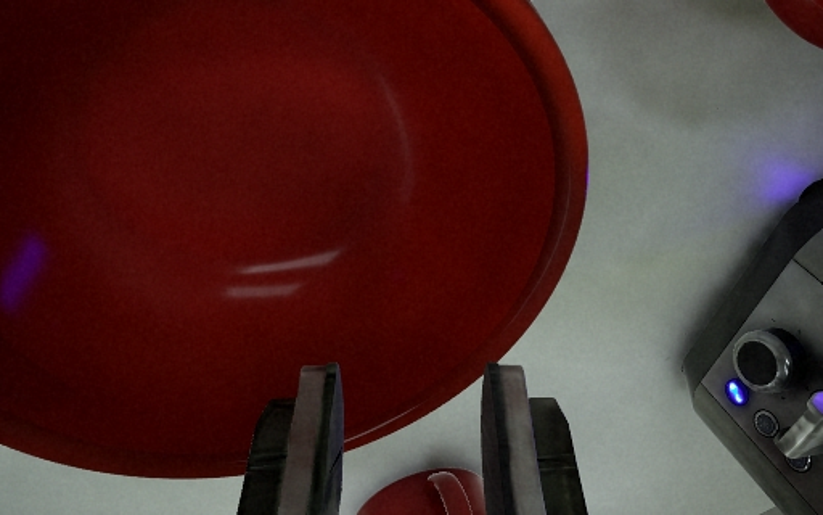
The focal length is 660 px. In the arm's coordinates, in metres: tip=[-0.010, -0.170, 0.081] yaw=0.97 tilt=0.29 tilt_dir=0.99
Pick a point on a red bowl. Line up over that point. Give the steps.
Red bowl: at (21, 372)
Going straight down, the gripper lands at: (319, 134)
Error right in the picture ≈ -0.089 m
Error up in the picture ≈ -0.032 m
Picture right, in the arm's axes = (cos(yaw), sin(yaw)) = (cos(0.97), sin(0.97)) = (0.565, 0.825)
Picture up, in the arm's axes = (-sin(yaw), cos(yaw)) = (-0.825, 0.565)
Move = error right · picture right + error up · picture up = -0.089 · (0.565, 0.825) + (-0.032) · (-0.825, 0.565) = (-0.024, -0.092) m
Target = tip + move = (-0.010, -0.170) + (-0.024, -0.092) = (-0.034, -0.262) m
Distance to move = √((-0.024)² + (-0.092)²) = 0.095 m
Lined up before the move (within 0.02 m)? 0.095 ≥ 0.02, so no
